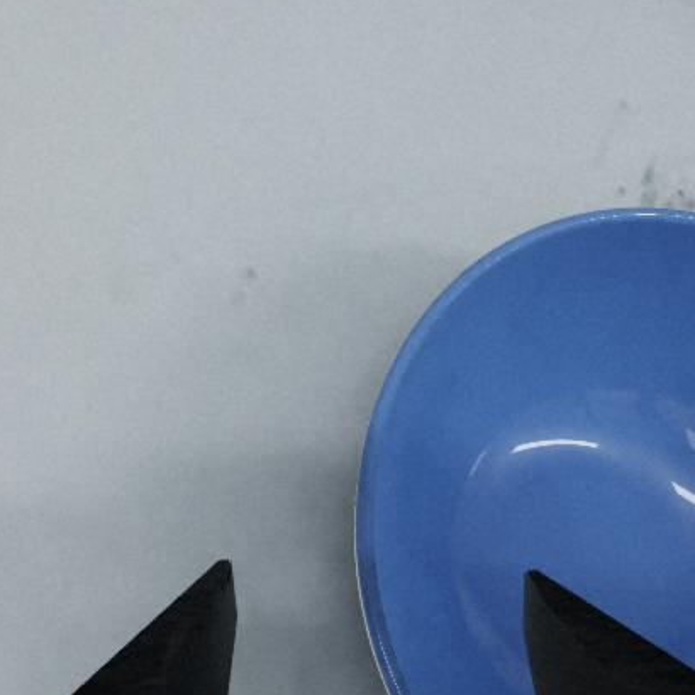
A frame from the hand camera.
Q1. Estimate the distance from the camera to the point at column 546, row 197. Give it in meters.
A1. 0.235

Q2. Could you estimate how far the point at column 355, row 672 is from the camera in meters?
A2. 0.180

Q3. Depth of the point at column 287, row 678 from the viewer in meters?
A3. 0.177

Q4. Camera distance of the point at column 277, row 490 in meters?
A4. 0.192

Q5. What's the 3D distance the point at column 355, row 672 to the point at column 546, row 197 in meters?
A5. 0.141

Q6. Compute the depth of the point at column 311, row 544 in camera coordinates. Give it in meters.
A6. 0.189

